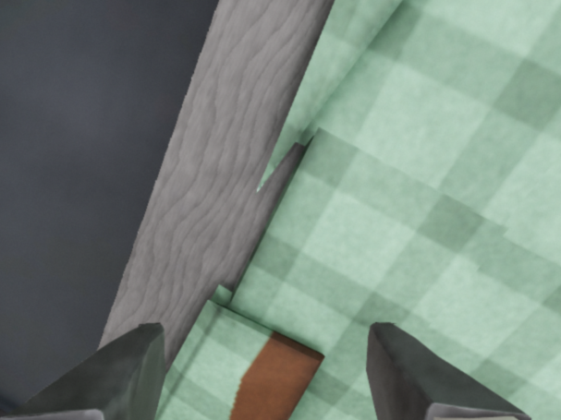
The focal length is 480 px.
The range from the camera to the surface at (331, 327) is 0.16 m.
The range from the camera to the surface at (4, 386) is 0.41 m.
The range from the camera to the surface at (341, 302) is 0.16 m.
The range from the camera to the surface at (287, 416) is 0.18 m.
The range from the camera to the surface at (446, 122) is 0.13 m.
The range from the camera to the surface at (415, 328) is 0.16 m.
